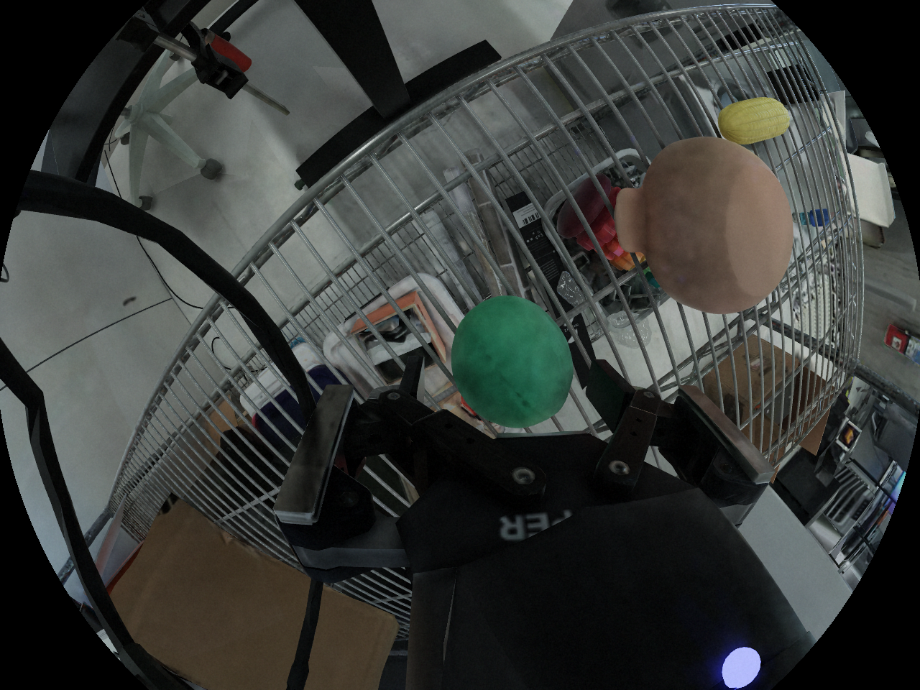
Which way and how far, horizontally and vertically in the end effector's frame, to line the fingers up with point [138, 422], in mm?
Left: 369 mm / down: 83 mm
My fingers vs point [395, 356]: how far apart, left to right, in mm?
Left: 64 mm
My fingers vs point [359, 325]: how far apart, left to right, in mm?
Left: 200 mm
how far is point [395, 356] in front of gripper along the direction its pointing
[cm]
2.5 cm
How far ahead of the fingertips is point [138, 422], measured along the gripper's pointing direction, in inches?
0.8 in
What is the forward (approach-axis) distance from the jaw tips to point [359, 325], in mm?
385 mm
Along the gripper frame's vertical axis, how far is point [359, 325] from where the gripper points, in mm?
Down: 98 mm
